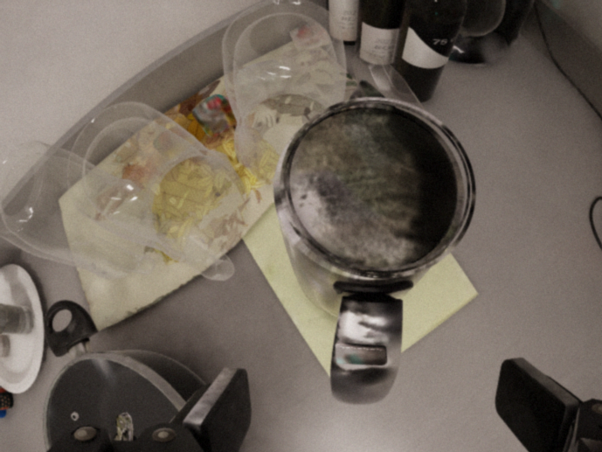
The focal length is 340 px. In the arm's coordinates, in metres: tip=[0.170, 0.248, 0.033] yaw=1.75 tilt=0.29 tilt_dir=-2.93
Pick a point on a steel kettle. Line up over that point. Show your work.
Steel kettle: at (347, 216)
Where the gripper would land: (362, 356)
Error right in the image ~ -0.009 m
Error up in the image ~ 0.076 m
Image right, in the arm's axes = (cos(yaw), sin(yaw)) = (cos(1.75), sin(1.75)) = (-0.178, 0.984)
Image up, in the arm's axes = (-sin(yaw), cos(yaw)) = (-0.984, -0.178)
Move = error right * image right + error up * image up = -0.009 * (-0.178, 0.984) + 0.076 * (-0.984, -0.178) = (-0.073, -0.022) m
New position = tip + move = (0.170, 0.248) + (-0.073, -0.022) = (0.097, 0.226) m
Distance to move = sqrt((-0.073)**2 + (-0.022)**2) = 0.076 m
Already lined up (within 0.02 m)? 0.076 >= 0.02, so no
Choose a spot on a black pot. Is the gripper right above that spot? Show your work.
Black pot: at (72, 334)
Where the gripper would land: (362, 356)
Error right in the image ~ -0.311 m
Error up in the image ~ -0.013 m (measured parallel to the ground, though from here the point appears above the landing spot)
Image right, in the arm's axes = (cos(yaw), sin(yaw)) = (cos(1.75), sin(1.75)) = (-0.178, 0.984)
Image up, in the arm's axes = (-sin(yaw), cos(yaw)) = (-0.984, -0.178)
Move = error right * image right + error up * image up = -0.311 * (-0.178, 0.984) + (-0.013) * (-0.984, -0.178) = (0.068, -0.304) m
New position = tip + move = (0.170, 0.248) + (0.068, -0.304) = (0.238, -0.056) m
Distance to move = sqrt(0.068**2 + (-0.304)**2) = 0.312 m
Lined up (within 0.02 m)? 0.312 >= 0.02, so no
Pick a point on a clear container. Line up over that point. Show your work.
Clear container: at (143, 205)
Where the gripper would land: (362, 356)
Error right in the image ~ -0.153 m
Error up in the image ~ 0.097 m
Image right, in the arm's axes = (cos(yaw), sin(yaw)) = (cos(1.75), sin(1.75)) = (-0.178, 0.984)
Image up, in the arm's axes = (-sin(yaw), cos(yaw)) = (-0.984, -0.178)
Move = error right * image right + error up * image up = -0.153 * (-0.178, 0.984) + 0.097 * (-0.984, -0.178) = (-0.068, -0.168) m
New position = tip + move = (0.170, 0.248) + (-0.068, -0.168) = (0.102, 0.080) m
Distance to move = sqrt((-0.068)**2 + (-0.168)**2) = 0.181 m
Already lined up (within 0.02 m)? 0.181 >= 0.02, so no
